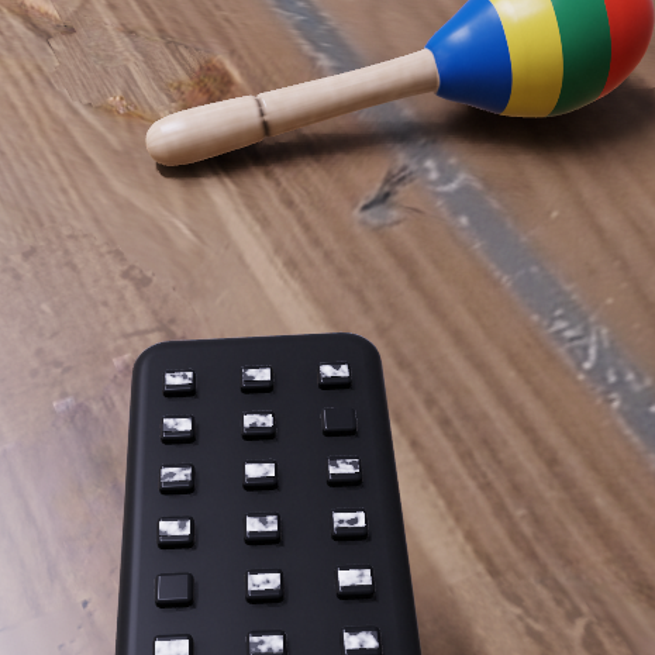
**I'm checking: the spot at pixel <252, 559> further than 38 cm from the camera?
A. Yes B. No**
B. No

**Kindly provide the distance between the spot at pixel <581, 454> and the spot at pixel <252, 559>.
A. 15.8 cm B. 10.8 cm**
A. 15.8 cm

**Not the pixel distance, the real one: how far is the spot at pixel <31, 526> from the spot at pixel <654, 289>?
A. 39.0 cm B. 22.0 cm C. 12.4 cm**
B. 22.0 cm

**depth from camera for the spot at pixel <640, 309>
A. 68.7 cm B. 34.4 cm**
B. 34.4 cm

